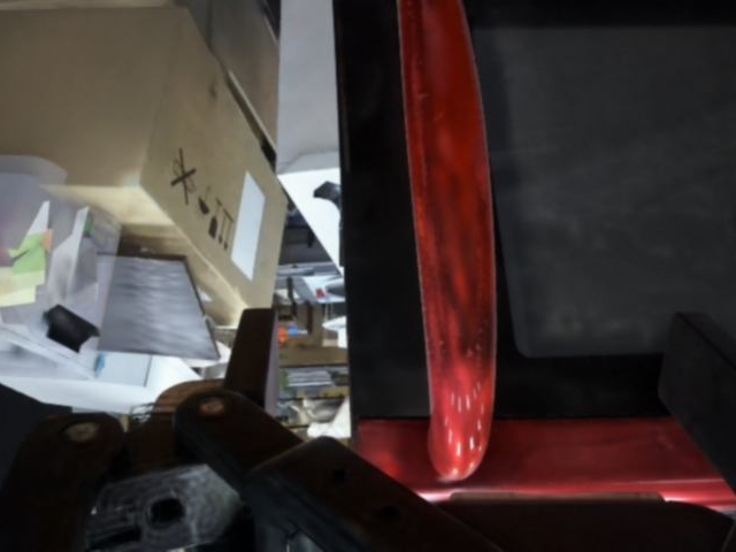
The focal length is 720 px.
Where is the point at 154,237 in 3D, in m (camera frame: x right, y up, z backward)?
(-0.382, 0.069, -1.282)

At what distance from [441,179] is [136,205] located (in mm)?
1021

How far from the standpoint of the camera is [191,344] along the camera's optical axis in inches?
56.26

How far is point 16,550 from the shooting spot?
0.08 m

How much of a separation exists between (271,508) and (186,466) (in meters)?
0.02

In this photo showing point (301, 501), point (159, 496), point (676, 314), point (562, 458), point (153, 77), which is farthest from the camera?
point (153, 77)

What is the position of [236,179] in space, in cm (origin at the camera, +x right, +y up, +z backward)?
(-28.0, 20.4, -152.7)

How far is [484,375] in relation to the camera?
211mm

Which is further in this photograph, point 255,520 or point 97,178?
point 97,178

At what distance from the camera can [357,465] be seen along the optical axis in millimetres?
89

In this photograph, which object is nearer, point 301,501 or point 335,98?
point 301,501

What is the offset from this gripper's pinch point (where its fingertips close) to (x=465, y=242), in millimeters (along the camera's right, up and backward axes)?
(7, 23, -47)

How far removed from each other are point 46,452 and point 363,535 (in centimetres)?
4.8

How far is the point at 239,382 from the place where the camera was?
12.1 cm

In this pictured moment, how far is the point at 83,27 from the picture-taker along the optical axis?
1.25 m

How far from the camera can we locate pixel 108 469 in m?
0.10

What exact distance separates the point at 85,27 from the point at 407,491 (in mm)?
1347

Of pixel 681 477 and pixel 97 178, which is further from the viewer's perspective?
pixel 97 178

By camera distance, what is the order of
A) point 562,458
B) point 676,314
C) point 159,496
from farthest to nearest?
point 562,458 → point 676,314 → point 159,496

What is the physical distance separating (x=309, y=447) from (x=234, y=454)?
0.01m

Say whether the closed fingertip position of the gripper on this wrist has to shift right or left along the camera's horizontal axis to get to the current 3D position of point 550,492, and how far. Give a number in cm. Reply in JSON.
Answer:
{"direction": "right", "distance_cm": 3.7}

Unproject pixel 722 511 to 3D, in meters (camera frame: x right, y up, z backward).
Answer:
(0.119, -0.079, -0.245)

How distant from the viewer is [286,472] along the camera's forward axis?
87mm

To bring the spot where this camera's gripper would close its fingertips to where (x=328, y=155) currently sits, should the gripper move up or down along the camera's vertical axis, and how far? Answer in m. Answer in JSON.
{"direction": "up", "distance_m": 0.110}

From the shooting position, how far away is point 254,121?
1647 millimetres

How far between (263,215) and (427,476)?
153.2 cm

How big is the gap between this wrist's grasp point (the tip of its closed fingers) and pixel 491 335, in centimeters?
4.7
